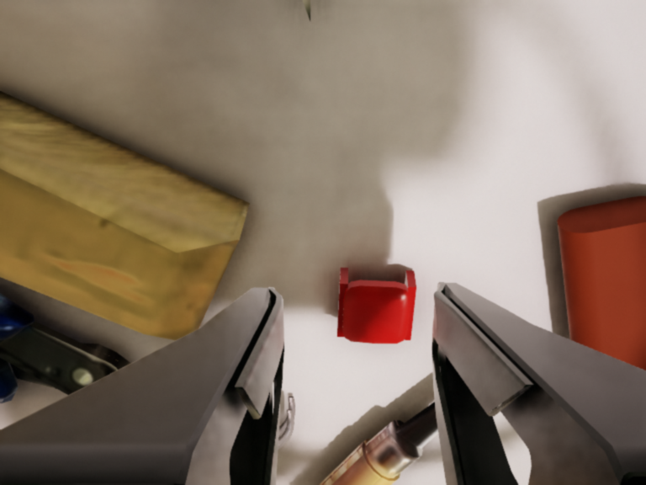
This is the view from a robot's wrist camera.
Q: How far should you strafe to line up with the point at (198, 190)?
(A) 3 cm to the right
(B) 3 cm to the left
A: B
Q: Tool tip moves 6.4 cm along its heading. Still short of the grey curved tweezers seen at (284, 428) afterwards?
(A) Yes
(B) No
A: B
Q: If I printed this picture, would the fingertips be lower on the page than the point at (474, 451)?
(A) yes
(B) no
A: B
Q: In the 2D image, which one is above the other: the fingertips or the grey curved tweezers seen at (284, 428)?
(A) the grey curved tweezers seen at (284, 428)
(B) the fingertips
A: B
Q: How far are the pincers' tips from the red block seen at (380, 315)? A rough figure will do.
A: 2 cm
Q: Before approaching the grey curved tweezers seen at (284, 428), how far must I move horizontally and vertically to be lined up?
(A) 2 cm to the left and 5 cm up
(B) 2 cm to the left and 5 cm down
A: B
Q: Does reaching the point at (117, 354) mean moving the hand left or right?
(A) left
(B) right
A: A
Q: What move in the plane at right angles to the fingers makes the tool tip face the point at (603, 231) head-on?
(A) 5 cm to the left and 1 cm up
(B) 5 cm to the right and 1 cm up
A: B
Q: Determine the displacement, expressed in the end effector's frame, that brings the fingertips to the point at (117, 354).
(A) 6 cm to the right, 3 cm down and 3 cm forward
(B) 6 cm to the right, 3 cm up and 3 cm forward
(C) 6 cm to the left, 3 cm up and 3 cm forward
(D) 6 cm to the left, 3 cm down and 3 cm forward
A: D
